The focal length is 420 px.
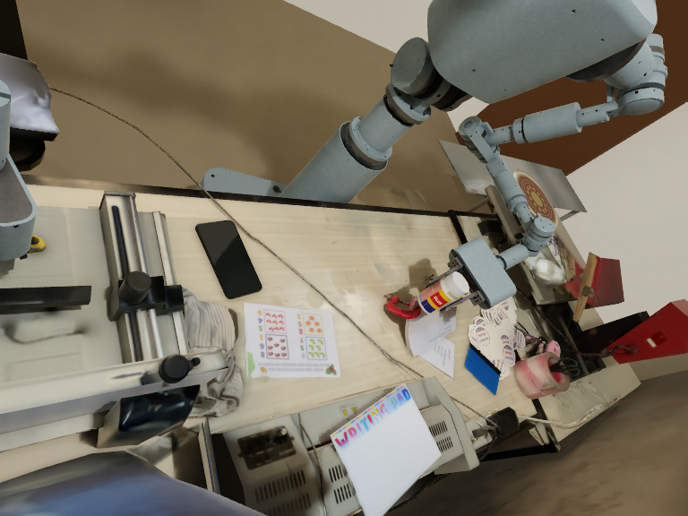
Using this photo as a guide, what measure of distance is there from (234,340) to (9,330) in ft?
1.075

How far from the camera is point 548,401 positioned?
1306 mm

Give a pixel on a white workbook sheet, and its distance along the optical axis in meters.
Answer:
(275, 347), 0.828 meters

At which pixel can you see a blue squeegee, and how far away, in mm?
[492, 376], 1184 mm

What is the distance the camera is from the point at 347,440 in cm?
70.3

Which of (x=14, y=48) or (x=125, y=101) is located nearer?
(x=14, y=48)

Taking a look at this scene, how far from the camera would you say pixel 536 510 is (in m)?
0.993

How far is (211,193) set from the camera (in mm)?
910

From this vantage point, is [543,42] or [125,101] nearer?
[543,42]

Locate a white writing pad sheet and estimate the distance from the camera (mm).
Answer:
(395, 440), 760 mm

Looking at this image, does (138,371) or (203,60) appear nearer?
(138,371)

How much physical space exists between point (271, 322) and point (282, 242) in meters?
0.205

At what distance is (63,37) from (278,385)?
5.921ft

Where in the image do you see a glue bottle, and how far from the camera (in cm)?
(432, 305), 91.8 cm

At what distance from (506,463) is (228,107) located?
1.977m

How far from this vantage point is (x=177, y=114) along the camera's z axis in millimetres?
1892

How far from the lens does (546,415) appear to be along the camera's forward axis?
1.268 metres

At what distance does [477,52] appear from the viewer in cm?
73.3

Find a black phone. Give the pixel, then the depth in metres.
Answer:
(228,240), 0.868 metres

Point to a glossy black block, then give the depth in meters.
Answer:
[142,421], 0.493 meters

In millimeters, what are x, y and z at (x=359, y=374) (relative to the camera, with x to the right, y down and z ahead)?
(35, 257, 922)

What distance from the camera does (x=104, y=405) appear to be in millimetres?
534

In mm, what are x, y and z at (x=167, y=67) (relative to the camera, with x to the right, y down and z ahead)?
(-842, -906, 1983)
